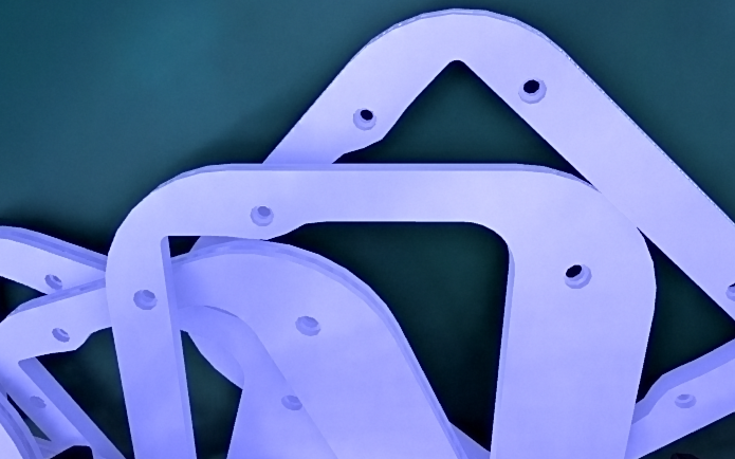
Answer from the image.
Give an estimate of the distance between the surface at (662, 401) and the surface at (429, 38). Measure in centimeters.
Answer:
7.5
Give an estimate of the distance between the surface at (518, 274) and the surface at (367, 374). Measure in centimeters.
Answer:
3.0
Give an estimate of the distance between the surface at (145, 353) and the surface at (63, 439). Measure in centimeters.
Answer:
5.1
